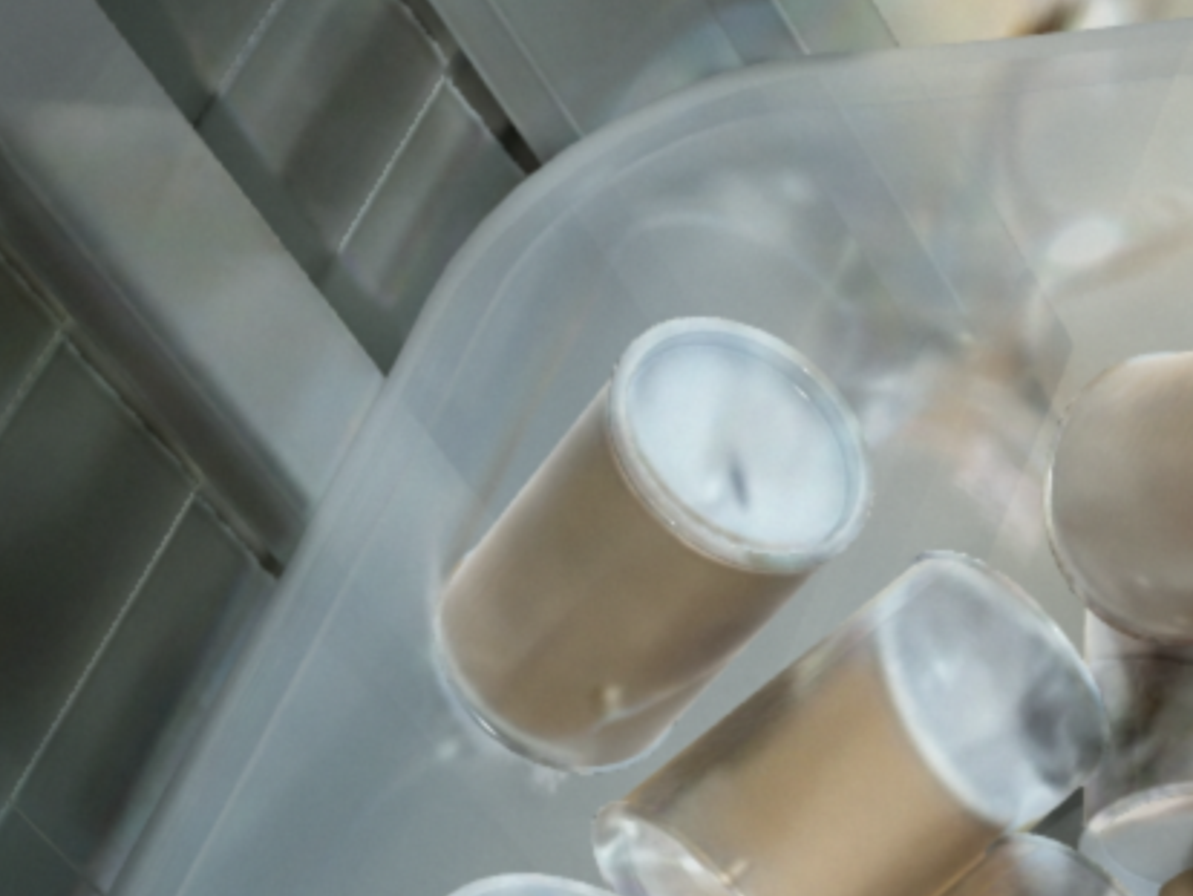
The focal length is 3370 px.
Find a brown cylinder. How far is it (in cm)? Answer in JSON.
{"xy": [698, 554], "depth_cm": 71.9}
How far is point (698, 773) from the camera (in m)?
0.711
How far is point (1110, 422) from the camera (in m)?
0.714
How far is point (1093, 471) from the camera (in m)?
0.714
